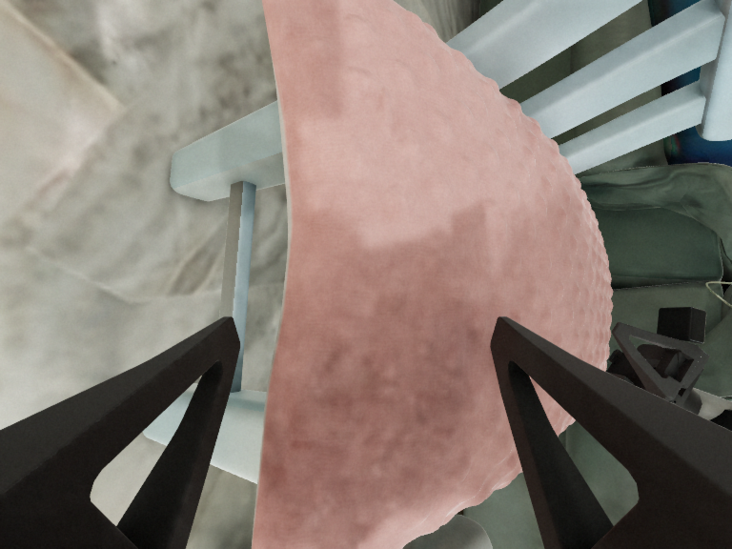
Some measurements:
Work out whether point (283, 237) or point (509, 35) is the more distant one.
point (283, 237)
Tell me the distance between point (503, 189) and point (478, 431).
4.0 inches
Need depth of point (503, 189) from the camera.
5.8 inches
